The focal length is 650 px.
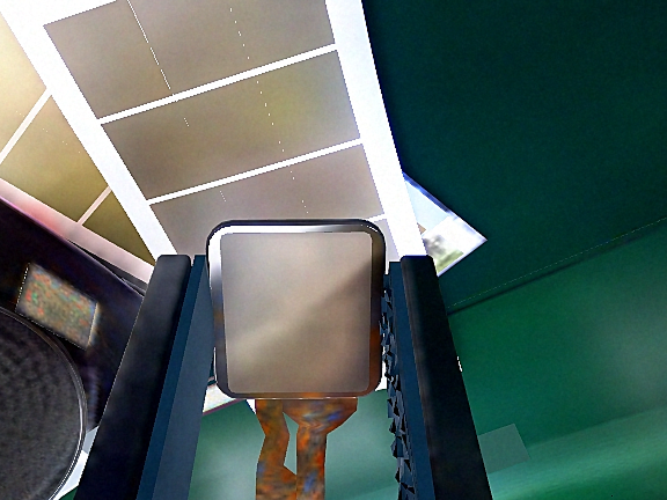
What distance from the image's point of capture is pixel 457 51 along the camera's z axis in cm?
21.6

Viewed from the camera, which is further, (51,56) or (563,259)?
(563,259)

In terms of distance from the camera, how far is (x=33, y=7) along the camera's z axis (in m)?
0.19

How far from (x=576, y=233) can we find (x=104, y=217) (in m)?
0.19

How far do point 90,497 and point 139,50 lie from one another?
15.6 cm

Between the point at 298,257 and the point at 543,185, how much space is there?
6.28 inches

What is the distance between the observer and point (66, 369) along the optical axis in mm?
232

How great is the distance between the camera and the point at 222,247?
122 millimetres

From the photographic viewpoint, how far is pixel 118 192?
23.6 centimetres

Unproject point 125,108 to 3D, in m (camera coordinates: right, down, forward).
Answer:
(-0.069, -0.047, 0.214)

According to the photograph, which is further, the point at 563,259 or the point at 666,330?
the point at 666,330

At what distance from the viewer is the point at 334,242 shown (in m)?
0.12

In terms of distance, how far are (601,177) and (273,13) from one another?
5.55 inches

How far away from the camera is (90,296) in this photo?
0.24 m

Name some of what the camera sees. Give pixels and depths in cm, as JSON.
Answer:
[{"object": "small screen", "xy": [310, 364], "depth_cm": 13.1}, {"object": "grey-brown rectangle", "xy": [104, 82], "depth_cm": 20.8}]

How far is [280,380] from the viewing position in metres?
0.13

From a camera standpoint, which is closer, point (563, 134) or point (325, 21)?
point (325, 21)

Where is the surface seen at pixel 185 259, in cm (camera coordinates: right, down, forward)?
(-2.7, 0.2, 11.8)
